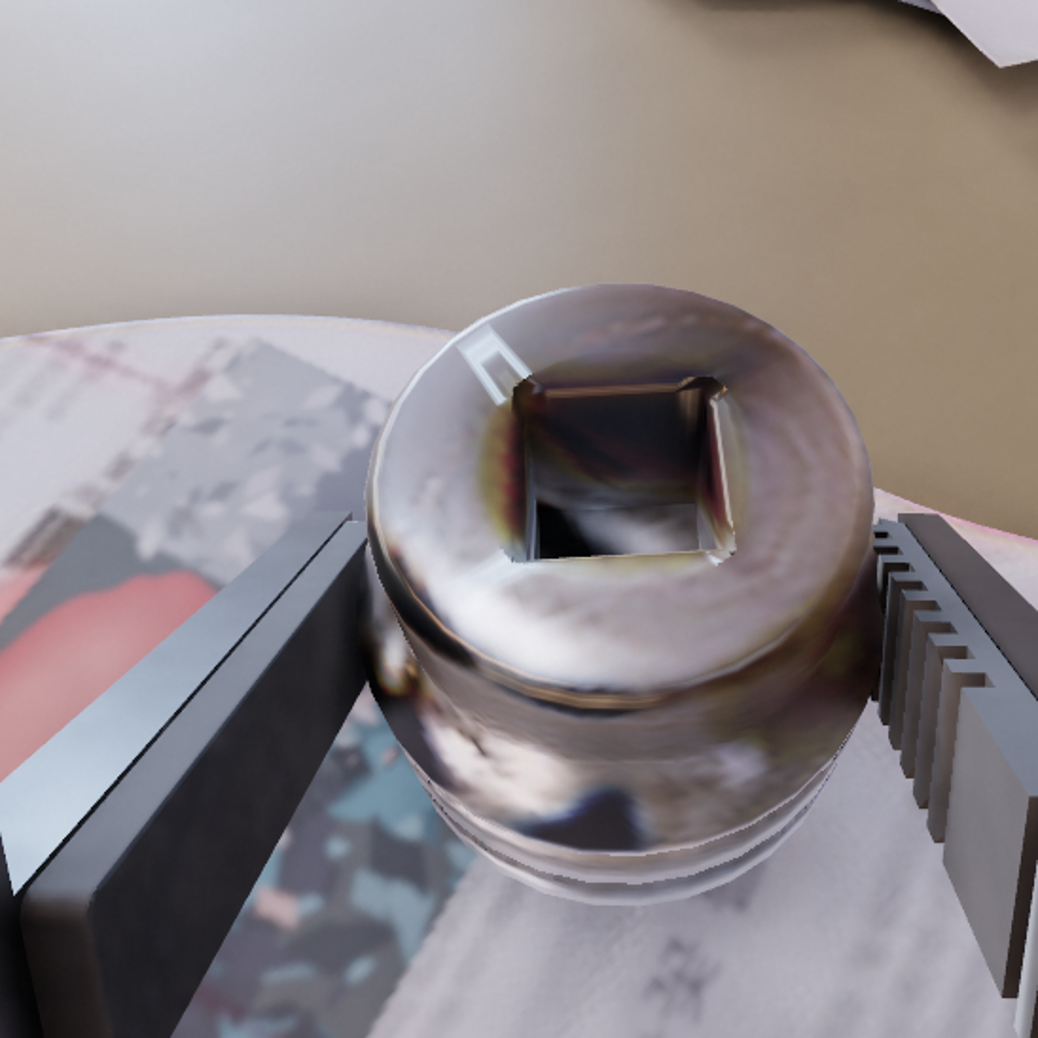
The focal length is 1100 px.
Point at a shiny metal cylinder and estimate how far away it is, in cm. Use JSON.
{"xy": [705, 518], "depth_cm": 8.3}
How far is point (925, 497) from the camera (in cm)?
15.1
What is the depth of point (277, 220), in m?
0.18
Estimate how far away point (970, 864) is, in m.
0.06
